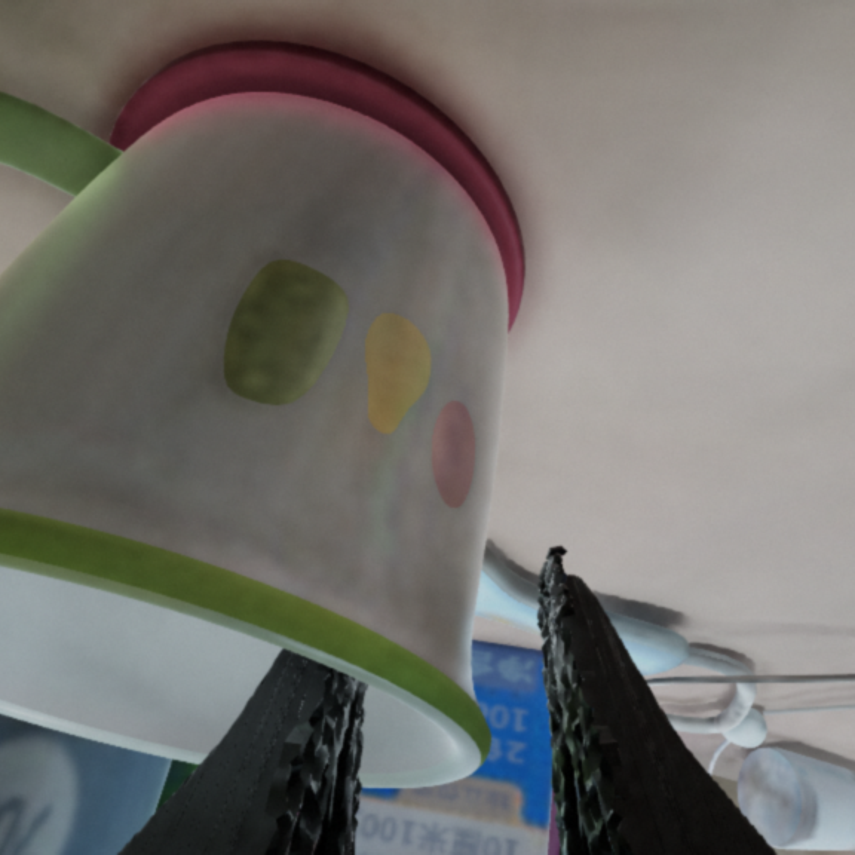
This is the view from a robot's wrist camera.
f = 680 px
(1) Does the spot at pixel <536, 763> lie on the left-hand or right-hand side of the gripper?
Solution: right
(2) how far is the spot at pixel <388, 220> off the gripper centerline, left or right?
Solution: 0.4 inches left
(3) How far do the arm's fingertips sit from the spot at pixel <85, 636>?
Solution: approximately 3.0 inches
(4) With 3 inches more along my pointing direction, would I still be short of the spot at pixel <388, 220>? Return a boolean.
Solution: false
(5) how far do the fingers have to go forward to get to the spot at pixel <536, 763>
Solution: approximately 2.7 inches
